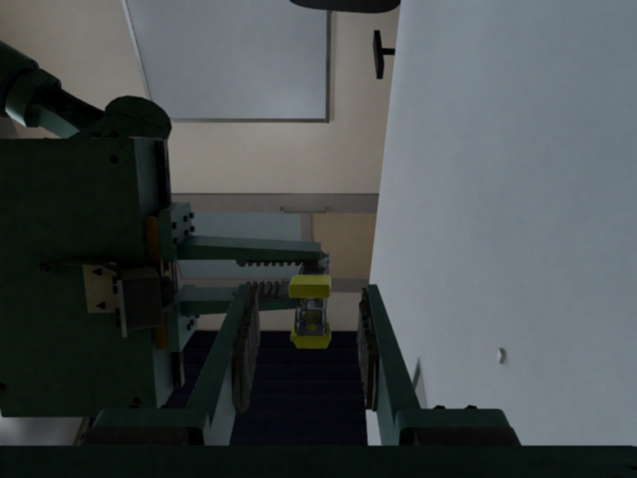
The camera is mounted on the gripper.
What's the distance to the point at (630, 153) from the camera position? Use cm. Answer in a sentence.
The distance between the lens and the point at (630, 153) is 28.9 centimetres.

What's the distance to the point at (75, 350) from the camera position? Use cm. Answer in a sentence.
The distance between the lens and the point at (75, 350) is 25.3 centimetres.

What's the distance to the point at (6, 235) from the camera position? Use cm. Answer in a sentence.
The distance between the lens and the point at (6, 235) is 24.0 centimetres.

